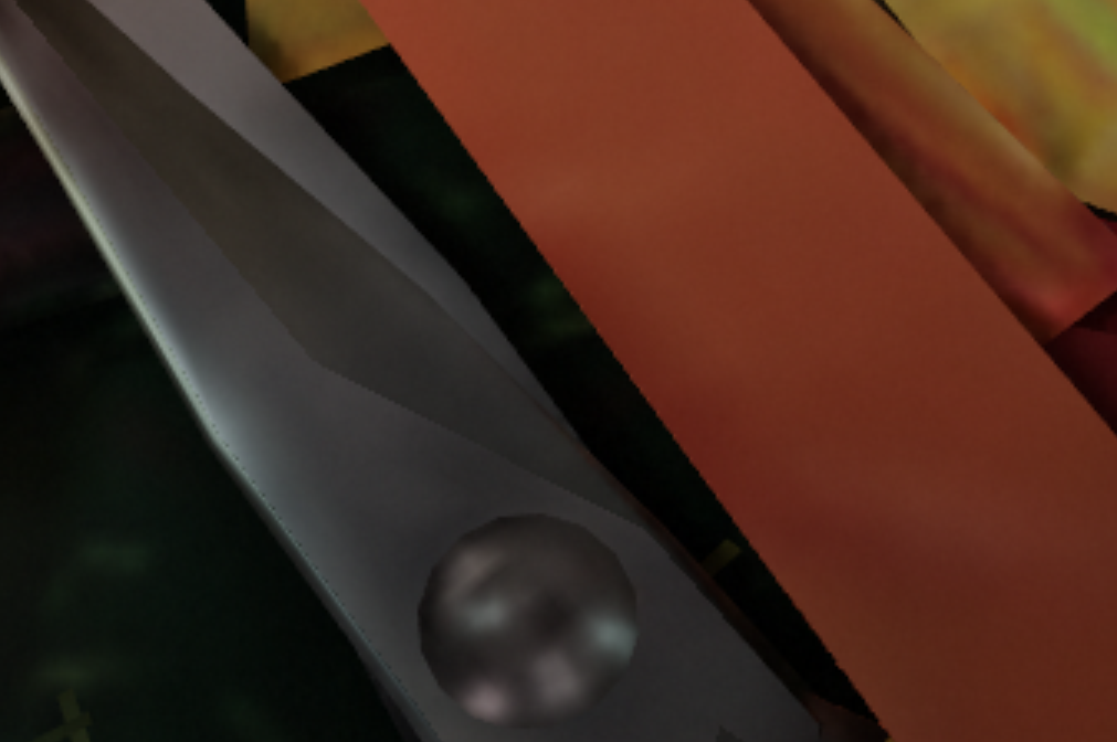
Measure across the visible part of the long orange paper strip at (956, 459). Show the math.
Actual size ≈ 2.0 cm
Edge pixels: (782, 585), (1067, 380)
Size in the image = √((1067 − 782)² + (585 − 380)²) = 351 px
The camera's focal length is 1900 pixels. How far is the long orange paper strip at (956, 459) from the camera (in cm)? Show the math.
Distance = focal length × actual size ÷ size in the image = 1900 × 2.0 ÷ 351 = 10.8 cm
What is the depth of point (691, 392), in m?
0.112
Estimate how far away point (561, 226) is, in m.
0.118
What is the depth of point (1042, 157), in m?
0.122
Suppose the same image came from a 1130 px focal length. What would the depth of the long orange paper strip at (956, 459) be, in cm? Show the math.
Distance = focal length × actual size ÷ size in the image = 1130 × 2.0 ÷ 351 = 6.4 cm
